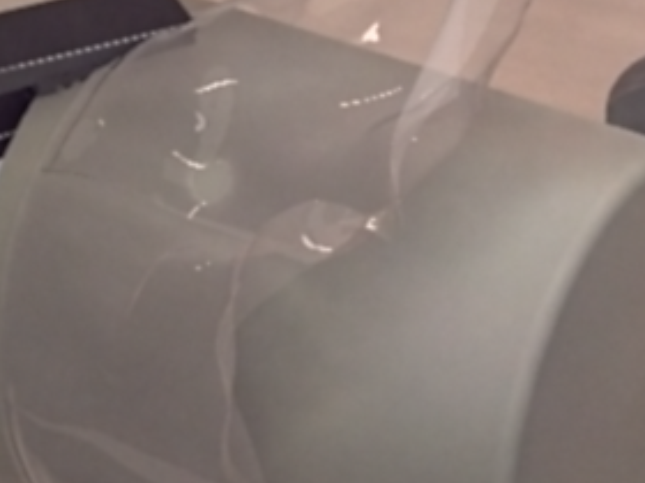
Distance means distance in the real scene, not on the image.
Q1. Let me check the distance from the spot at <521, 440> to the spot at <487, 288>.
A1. Straight line: 3.2 cm.

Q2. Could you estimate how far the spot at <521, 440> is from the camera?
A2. Its depth is about 58.4 cm.

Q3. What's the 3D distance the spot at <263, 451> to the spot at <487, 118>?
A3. That's roughly 8.8 cm.

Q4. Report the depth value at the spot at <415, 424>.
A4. The depth is 59.1 cm.

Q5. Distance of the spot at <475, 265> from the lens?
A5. The depth is 59.1 cm.

